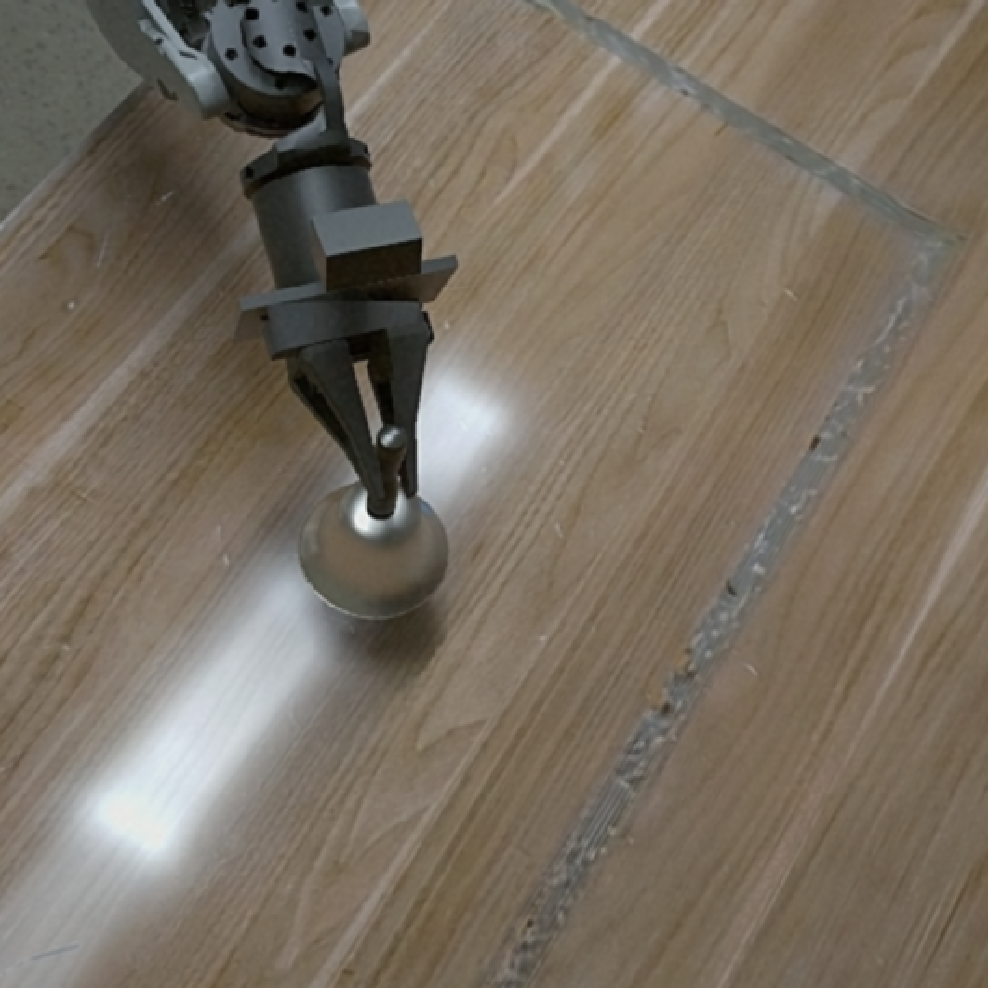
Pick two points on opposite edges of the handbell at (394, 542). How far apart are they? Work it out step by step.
Physical size ≈ 7.4 cm
Opposite edges: (334, 491), (441, 582)
Apparent size = √((441 - 334)² + (582 - 491)²) = 140 px
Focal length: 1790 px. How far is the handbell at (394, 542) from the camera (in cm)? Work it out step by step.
Distance = focal length · physical size / apparent size = 1790 · 7.4 / 140 = 94.6 cm
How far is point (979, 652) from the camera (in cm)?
103.0
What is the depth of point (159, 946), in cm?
86.5
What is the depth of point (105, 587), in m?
0.936
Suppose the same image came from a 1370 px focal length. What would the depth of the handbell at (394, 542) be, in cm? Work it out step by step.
Distance = focal length · physical size / apparent size = 1370 · 7.4 / 140 = 72.4 cm
